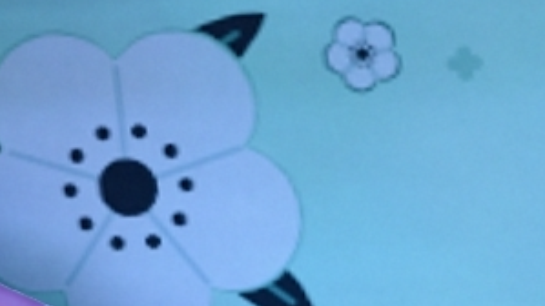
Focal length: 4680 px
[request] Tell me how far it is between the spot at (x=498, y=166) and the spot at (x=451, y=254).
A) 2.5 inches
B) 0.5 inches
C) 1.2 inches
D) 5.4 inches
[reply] B)
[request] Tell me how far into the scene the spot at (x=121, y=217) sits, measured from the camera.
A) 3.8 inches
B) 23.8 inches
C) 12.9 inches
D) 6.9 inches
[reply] B)
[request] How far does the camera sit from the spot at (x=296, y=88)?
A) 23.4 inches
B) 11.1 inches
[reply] A)
